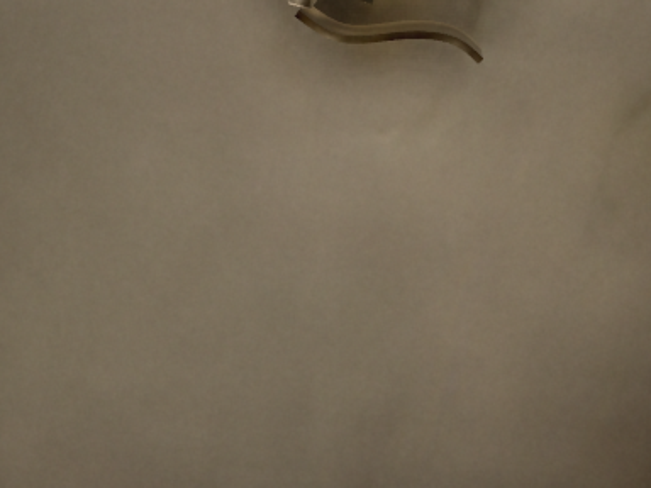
For this image, is the brass contact clip near (407, 33) less than 20 centimeters away from the camera? (Y/N)
Y

Estimate depth: the spot at (612, 44).
9.5 centimeters

how far is it the brass contact clip near (407, 33) to the spot at (612, 44)
2.0 centimeters

In this picture, how far from the camera is the spot at (346, 90)?
10.0 centimeters

For this image, determine the depth of the spot at (260, 414).
11.4 centimeters

how far is the spot at (346, 90) from the spot at (260, 414) in real life
3.9 centimeters

how far away is the spot at (560, 461) from the camera in this shot
11.3 centimeters

Depth to the spot at (244, 43), please.
9.9 centimeters

